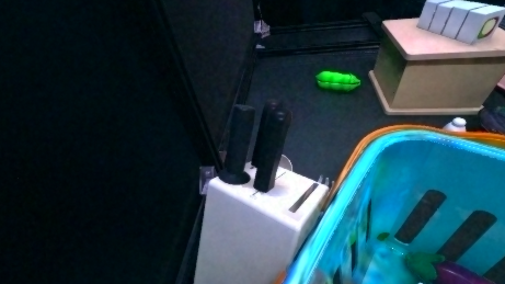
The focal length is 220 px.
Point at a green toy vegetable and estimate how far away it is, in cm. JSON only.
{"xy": [335, 77], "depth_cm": 43.1}
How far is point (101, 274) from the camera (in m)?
0.138
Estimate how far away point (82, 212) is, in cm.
12.7
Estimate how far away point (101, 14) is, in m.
0.141
